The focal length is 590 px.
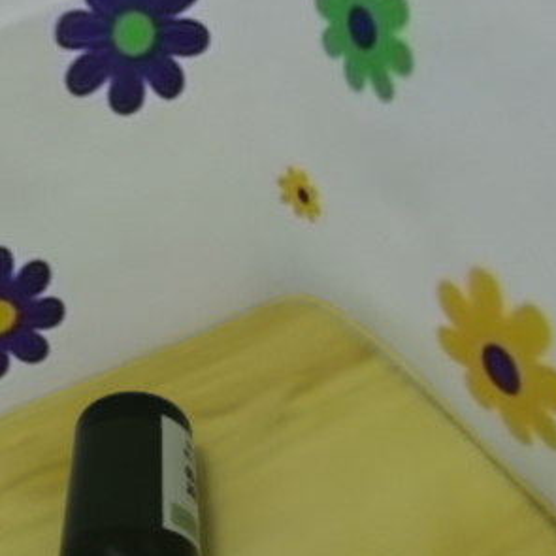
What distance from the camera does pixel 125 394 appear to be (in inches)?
8.00

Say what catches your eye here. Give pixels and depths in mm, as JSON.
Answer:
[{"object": "dark green oil bottle", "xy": [134, 438], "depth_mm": 186}]

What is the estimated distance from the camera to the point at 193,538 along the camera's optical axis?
16.8cm

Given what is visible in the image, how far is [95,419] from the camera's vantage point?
0.20 m

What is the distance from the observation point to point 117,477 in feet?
0.56

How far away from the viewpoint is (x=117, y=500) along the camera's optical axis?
16.3 cm

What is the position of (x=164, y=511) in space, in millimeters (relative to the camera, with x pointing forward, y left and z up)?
(165, 33, -71)

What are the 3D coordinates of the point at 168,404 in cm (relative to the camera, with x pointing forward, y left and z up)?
(20.8, 4.0, -4.6)

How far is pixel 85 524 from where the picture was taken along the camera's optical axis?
0.16 meters

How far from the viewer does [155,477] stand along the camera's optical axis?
6.87 inches

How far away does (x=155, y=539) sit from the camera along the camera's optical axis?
15.5cm
